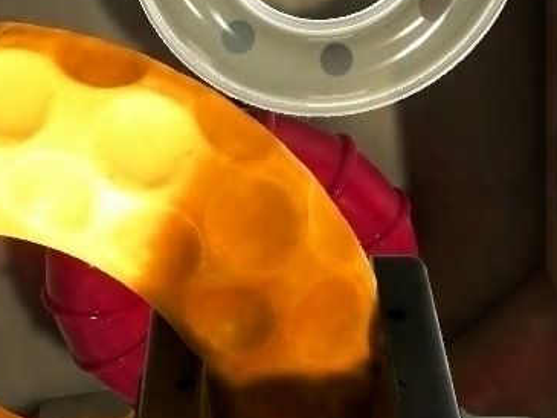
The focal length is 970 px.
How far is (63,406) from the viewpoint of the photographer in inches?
11.08

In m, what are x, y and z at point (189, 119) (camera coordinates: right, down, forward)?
(-0.009, -0.009, 0.097)

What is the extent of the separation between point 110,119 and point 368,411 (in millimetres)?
47

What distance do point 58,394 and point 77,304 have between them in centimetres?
6.2

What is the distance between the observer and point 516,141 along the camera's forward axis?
243 millimetres

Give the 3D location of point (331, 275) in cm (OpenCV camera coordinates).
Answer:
(0.6, 0.7, 10.3)

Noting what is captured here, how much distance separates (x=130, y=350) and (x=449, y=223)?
89 millimetres

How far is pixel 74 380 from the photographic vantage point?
28.2cm

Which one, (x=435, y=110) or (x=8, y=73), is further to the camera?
(x=435, y=110)

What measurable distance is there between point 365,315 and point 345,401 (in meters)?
0.01

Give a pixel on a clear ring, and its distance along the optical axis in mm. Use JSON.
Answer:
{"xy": [275, 61], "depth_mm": 206}

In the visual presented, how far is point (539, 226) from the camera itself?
0.845ft

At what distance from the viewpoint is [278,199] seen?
0.330 feet

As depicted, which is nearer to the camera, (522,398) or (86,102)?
(86,102)

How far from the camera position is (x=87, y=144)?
3.70 inches

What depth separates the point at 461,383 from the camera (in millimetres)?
266

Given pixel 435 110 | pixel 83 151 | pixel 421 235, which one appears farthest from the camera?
pixel 421 235

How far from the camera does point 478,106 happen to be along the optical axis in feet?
0.78
